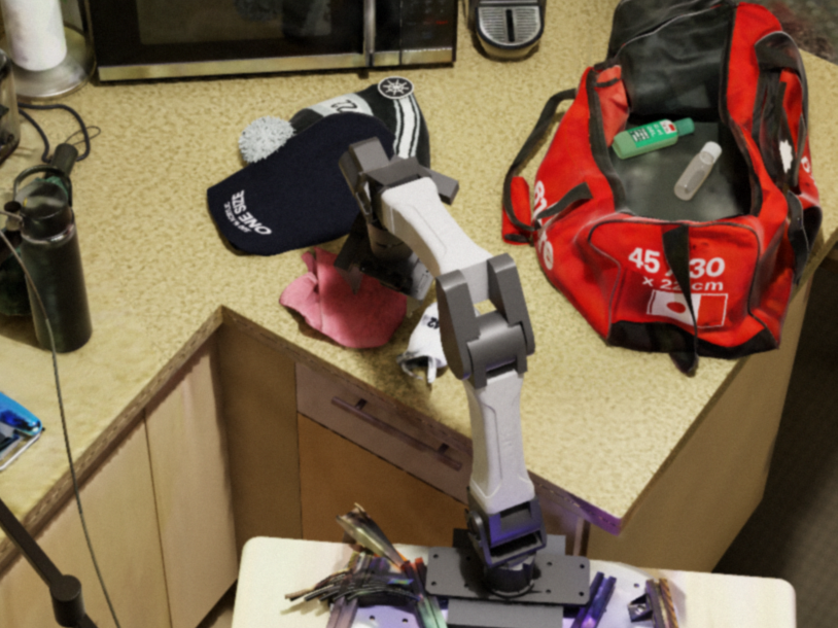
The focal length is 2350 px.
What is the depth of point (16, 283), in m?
3.050
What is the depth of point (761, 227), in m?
2.906
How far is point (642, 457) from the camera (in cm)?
292.0
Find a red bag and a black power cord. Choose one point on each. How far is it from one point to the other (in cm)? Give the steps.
Red bag: at (731, 89), depth ≈ 306.8 cm
Black power cord: at (47, 162), depth ≈ 324.6 cm
Gap across the image ≈ 91.7 cm
Depth gap = 324.6 − 306.8 = 17.8 cm
Total distance = √(gap across the image² + depth gap²) = √(91.7² + 17.8²) = 93.4 cm
